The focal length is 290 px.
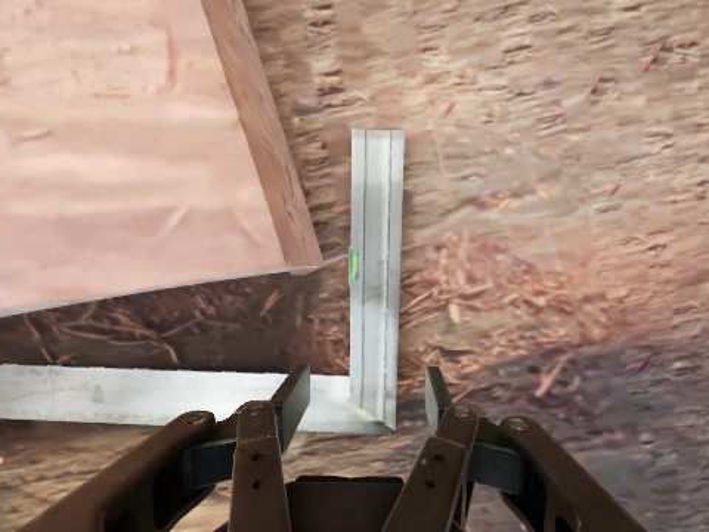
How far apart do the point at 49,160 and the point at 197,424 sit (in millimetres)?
137

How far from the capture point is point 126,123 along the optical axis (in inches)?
5.60

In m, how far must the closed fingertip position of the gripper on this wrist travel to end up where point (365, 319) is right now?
0.055

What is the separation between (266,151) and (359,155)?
0.203ft

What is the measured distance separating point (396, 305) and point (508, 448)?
0.117 metres

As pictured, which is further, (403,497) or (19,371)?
(19,371)

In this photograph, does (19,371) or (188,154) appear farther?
(19,371)

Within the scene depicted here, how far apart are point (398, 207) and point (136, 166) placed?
0.443 ft

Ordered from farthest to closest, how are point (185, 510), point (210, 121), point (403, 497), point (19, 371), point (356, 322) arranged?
point (19, 371) → point (356, 322) → point (210, 121) → point (185, 510) → point (403, 497)

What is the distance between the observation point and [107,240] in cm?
15.1

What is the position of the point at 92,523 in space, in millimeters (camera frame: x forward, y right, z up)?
(72, -56, -56)

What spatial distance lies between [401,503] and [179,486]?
0.082 metres

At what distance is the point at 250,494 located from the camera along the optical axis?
0.071 meters

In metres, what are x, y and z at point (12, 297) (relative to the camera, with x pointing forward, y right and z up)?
(0.161, -0.158, -0.015)

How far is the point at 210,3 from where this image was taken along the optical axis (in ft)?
0.460

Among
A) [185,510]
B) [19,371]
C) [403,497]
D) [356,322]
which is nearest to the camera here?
[403,497]

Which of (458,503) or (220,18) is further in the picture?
(220,18)

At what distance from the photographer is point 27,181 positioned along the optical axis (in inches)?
5.98

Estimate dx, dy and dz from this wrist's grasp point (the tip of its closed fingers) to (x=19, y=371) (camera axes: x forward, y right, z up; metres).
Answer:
(0.106, -0.263, -0.021)

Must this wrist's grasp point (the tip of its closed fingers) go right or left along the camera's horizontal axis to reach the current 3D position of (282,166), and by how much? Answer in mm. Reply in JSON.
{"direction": "left", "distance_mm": 48}

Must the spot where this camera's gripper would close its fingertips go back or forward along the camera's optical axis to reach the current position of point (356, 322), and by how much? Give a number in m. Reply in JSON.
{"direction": "forward", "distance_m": 0.050}

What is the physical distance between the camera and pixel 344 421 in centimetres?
22.5

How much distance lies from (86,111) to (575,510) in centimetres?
22.5

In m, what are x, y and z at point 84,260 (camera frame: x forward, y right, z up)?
(0.153, -0.122, 0.003)

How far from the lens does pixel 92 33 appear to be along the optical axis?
0.139 meters

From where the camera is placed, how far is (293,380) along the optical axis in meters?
0.136

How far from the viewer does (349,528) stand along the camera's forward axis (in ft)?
0.220
